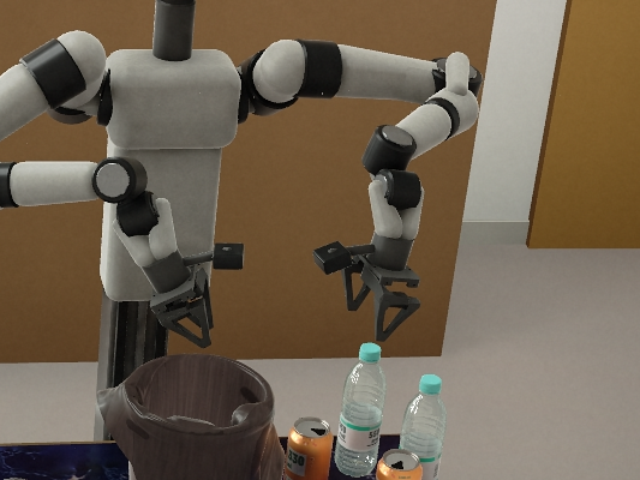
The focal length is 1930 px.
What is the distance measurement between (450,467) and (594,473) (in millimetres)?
335

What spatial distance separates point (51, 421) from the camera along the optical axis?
4367 mm

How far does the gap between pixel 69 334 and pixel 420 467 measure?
192.4 centimetres

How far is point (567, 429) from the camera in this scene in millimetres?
4571

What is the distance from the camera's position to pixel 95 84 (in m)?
2.826

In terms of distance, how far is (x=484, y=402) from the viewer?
4.636 metres

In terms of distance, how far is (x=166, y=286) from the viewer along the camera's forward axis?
265.9cm

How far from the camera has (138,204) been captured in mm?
2647

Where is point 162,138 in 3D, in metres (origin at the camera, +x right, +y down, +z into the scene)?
(-0.237, -0.153, 2.914)

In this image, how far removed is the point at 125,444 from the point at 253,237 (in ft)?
6.286

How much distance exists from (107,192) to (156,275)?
13.3 cm

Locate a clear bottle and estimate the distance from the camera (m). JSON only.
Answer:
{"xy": [360, 450], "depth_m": 2.908}

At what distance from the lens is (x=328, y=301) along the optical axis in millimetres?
4663

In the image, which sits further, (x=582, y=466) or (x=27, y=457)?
(x=582, y=466)

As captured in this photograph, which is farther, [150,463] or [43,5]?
[43,5]

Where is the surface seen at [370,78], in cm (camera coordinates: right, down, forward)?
(7.6, -24.3, 290.6)

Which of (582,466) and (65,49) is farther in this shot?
(582,466)

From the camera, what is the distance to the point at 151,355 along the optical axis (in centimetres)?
328.4
